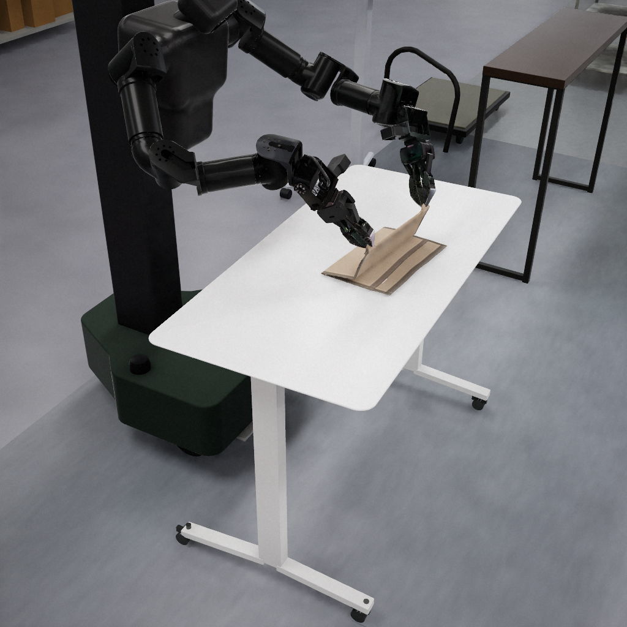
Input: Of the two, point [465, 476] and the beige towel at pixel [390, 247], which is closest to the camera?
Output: the beige towel at pixel [390, 247]
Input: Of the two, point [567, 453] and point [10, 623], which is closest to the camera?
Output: point [10, 623]
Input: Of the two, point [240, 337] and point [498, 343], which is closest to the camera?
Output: point [240, 337]
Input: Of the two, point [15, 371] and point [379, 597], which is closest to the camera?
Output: point [379, 597]
